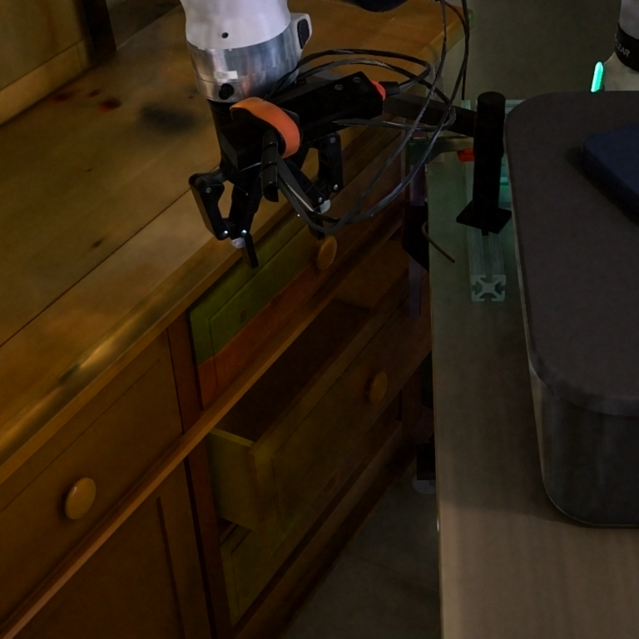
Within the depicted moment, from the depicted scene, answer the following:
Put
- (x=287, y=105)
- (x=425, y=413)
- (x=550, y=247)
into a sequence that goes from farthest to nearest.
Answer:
(x=425, y=413) → (x=550, y=247) → (x=287, y=105)

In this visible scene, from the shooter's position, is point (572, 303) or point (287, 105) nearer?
point (287, 105)

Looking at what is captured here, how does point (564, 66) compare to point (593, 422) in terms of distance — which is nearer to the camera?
point (593, 422)

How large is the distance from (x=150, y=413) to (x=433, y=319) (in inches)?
13.39

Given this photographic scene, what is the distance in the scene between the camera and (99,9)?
5.226ft

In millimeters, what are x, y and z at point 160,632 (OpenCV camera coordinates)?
(-209, 411, 1563)

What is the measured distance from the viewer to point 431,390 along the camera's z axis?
2.321m

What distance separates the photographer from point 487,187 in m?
1.391

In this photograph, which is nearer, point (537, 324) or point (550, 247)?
point (537, 324)

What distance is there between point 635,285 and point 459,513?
268 millimetres

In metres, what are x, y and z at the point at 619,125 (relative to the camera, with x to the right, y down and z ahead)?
(0.328, -0.212, 1.302)

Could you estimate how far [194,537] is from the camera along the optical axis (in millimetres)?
1548

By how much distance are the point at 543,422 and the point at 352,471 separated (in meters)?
0.932

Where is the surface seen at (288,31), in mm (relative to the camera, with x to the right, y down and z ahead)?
(-25, -235, 970)

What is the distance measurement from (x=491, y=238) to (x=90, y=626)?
2.160 ft

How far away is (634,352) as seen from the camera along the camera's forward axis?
3.315 ft

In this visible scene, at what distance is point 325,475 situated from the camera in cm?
163.5

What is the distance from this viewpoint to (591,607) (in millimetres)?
1039

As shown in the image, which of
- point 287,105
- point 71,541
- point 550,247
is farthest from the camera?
point 71,541

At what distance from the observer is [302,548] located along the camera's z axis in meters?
1.896

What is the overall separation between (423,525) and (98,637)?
780mm

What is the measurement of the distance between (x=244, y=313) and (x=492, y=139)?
36.7 centimetres

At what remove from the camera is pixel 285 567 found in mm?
1869
